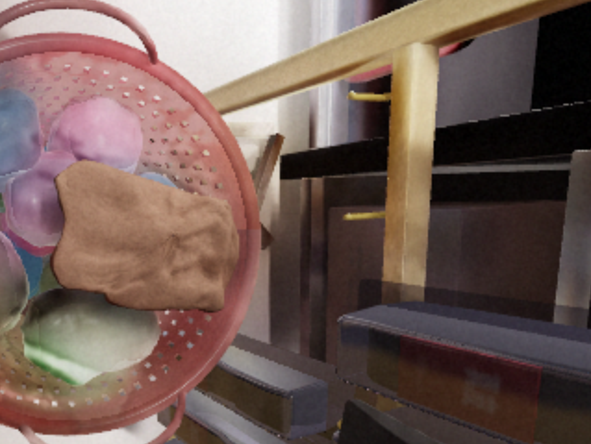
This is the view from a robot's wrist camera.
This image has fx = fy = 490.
**Question:** which is deeper point (160, 306) or point (275, 89)
Reply in plain English.
**Answer:** The farther one is point (275, 89).

**Question:** Please report the distance between the lens and point (452, 41). Reply in plain English.
**Answer:** Point (452, 41) sits about 15.1 in away.

**Question:** Tell me if the brown cloth located at (123, 230) is beyond 9.2 in from the camera. Return a boolean.
**Answer:** True

**Question:** Report the point-to-point distance between point (275, 89) and the brown cloth located at (123, 230). Reply in plain English.
**Answer:** roughly 7.9 in

**Question:** is point (165, 356) further away than 10 in from cam
Return a boolean.
**Answer:** True

**Question:** What's the depth of point (95, 197) in this frame? Reply in plain English.
**Answer:** Maybe 15.1 in.

